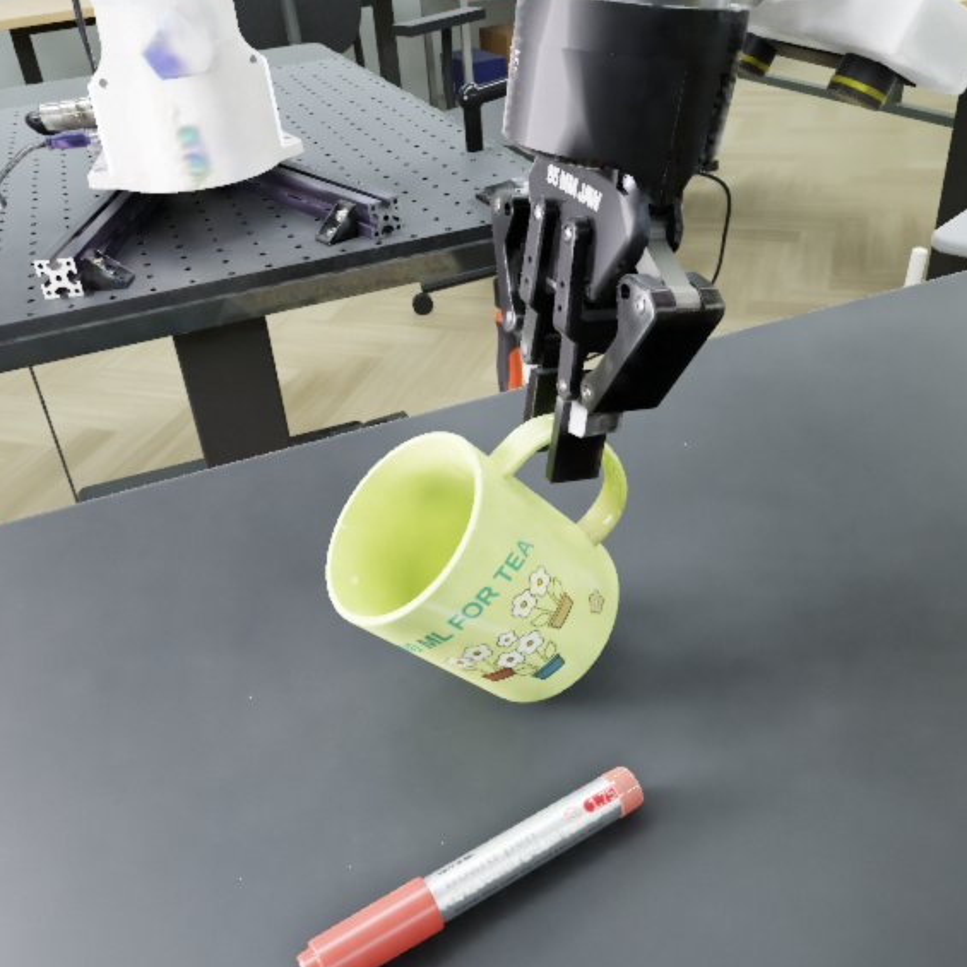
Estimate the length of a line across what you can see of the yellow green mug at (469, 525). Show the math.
Real size ≈ 12.0 cm
Opposite edges: (366, 474), (617, 600)
Size in pixels = sqrt((617 - 366)^2 + (600 - 474)^2) = 281 px
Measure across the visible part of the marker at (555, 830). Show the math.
Real size ≈ 9.0 cm
Opposite edges: (434, 900), (638, 783)
Size in pixels = sqrt((638 - 434)^2 + (900 - 783)^2) = 235 px
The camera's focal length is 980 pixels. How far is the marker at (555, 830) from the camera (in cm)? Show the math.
Distance = focal length * real size / size in pixels = 980 * 9.0 / 235 = 37.5 cm
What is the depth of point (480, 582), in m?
0.37
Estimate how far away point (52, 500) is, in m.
1.99
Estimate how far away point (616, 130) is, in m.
0.30
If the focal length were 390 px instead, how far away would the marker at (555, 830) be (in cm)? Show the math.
Distance = focal length * real size / size in pixels = 390 * 9.0 / 235 = 14.9 cm
